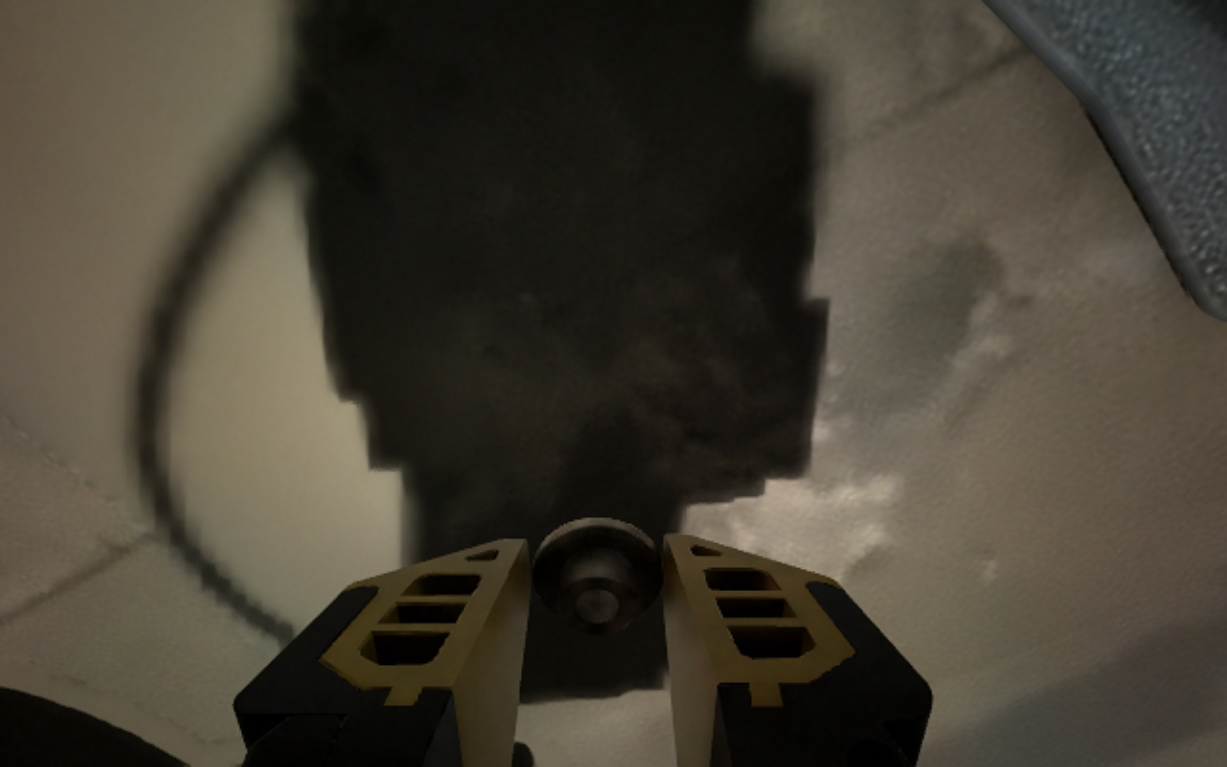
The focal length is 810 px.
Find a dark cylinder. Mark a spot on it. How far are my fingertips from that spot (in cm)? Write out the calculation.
Where the fingertips would meet: pixel (598, 565), depth ≈ 16.1 cm
Dark cylinder: pixel (606, 574), depth ≈ 15.0 cm
Forward = object depth - fingertip depth = 15.0 - 16.1 = -1.1 cm
Right of the fingertips ≈ 0.2 cm
Down from the fingertips ≈ -0.1 cm
Distance = √(forward² + right² + down²) = √((-1.1)² + 0.2² + (-0.1)²) = 1.1 cm
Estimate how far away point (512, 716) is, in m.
0.143
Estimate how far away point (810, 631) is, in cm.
11.2
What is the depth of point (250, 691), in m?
0.097
